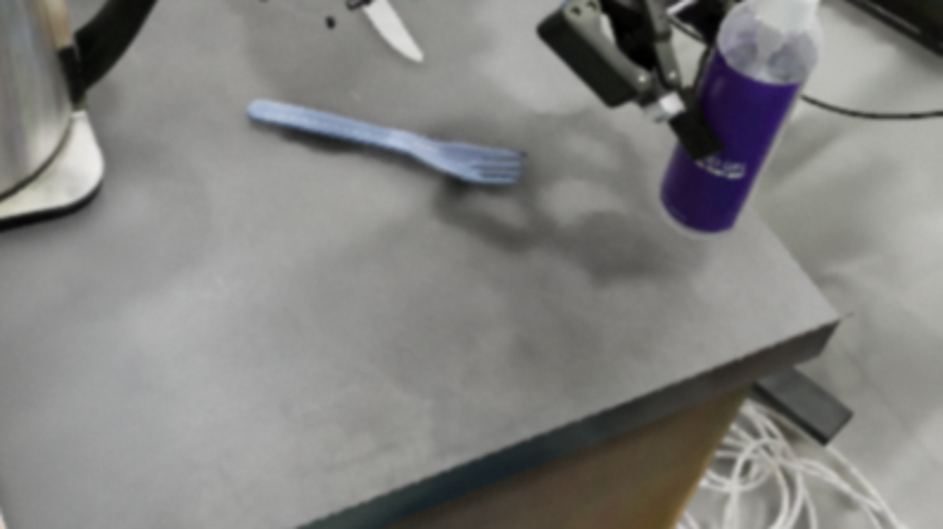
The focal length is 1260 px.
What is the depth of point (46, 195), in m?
0.719
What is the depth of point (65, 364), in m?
0.660
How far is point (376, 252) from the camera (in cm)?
72.0
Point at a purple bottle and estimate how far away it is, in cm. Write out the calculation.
Location: (773, 60)
Edge pixels: (698, 100), (779, 139)
Span in pixels = √((779 − 698)² + (139 − 100)²) = 90 px
Real span ≈ 4.5 cm
Distance from the camera = focal length × real span ÷ span in pixels = 1260 × 4.5 ÷ 90 = 63.0 cm
